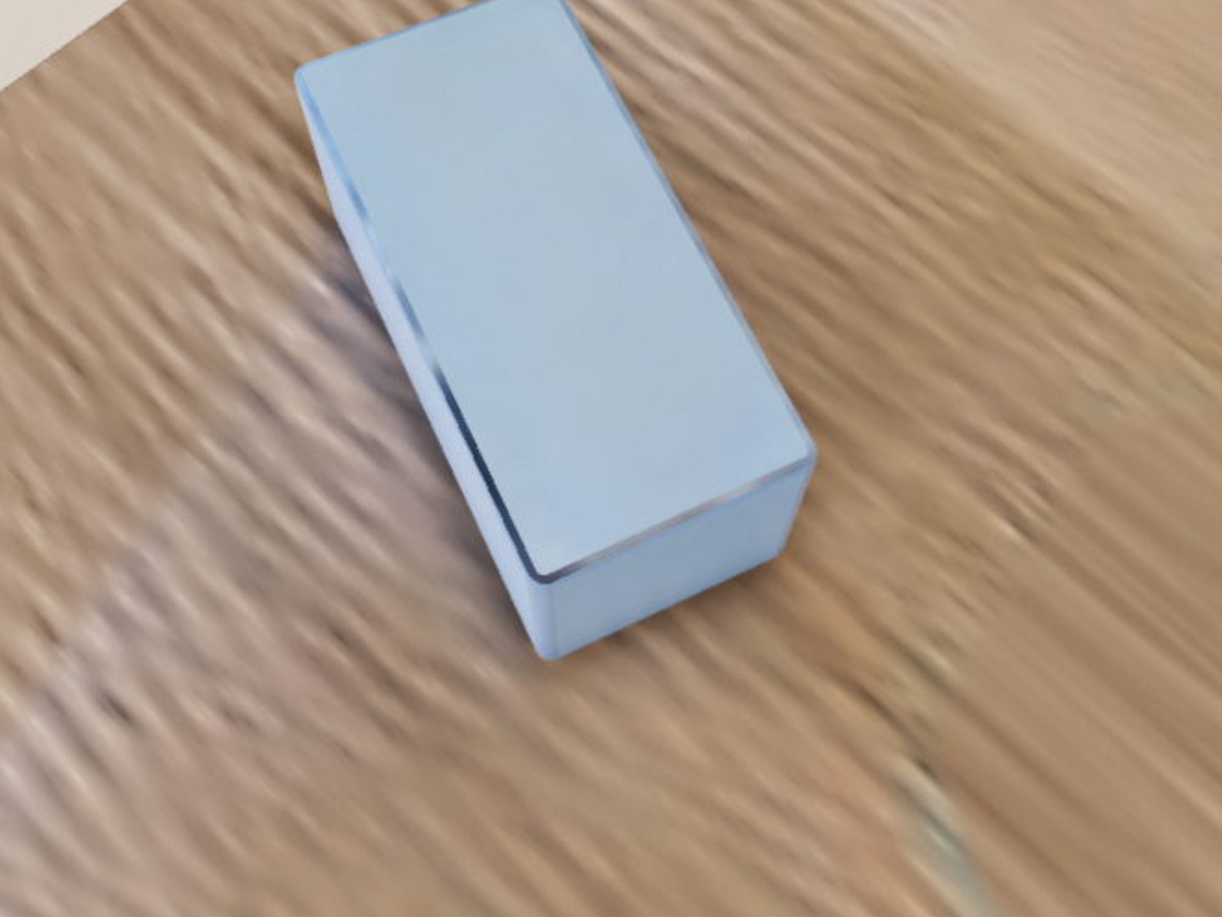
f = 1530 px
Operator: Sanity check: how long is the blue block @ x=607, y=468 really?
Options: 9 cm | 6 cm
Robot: 6 cm
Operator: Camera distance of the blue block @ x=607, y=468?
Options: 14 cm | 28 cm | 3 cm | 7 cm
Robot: 14 cm
